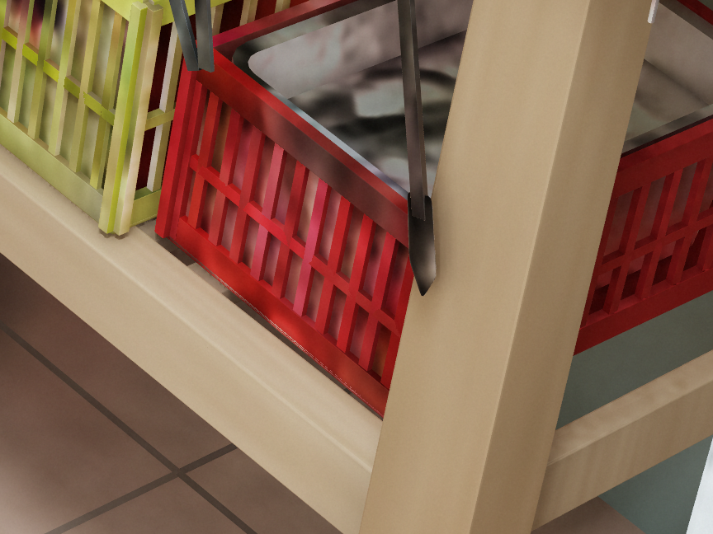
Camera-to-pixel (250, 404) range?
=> That's 7.8 ft.
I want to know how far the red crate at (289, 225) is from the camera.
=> It's roughly 7.8 ft from the lens.
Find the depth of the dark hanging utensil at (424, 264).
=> The depth is 7.2 ft.
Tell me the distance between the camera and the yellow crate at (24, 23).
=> It's 8.1 ft away.
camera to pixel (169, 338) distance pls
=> About 7.9 ft from the camera.
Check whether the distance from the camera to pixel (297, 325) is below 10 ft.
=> Yes
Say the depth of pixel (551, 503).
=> 7.8 ft.
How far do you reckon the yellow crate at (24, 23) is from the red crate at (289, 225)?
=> Close to 0.8 ft.
